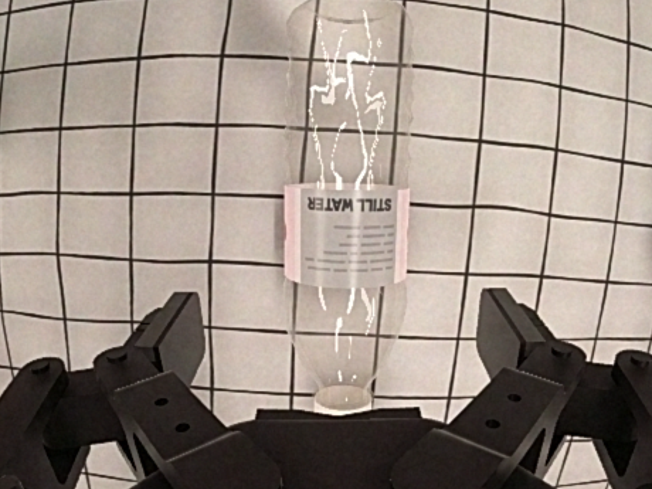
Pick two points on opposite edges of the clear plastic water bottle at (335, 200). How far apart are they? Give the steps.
Physical size ≈ 5.6 cm
Edge pixels: (285, 199), (409, 203)
Size in the image = √((409 - 285)² + (203 - 199)²) = 124 px
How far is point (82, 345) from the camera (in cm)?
27.6
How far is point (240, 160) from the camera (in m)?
0.259
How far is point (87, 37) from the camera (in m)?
0.234
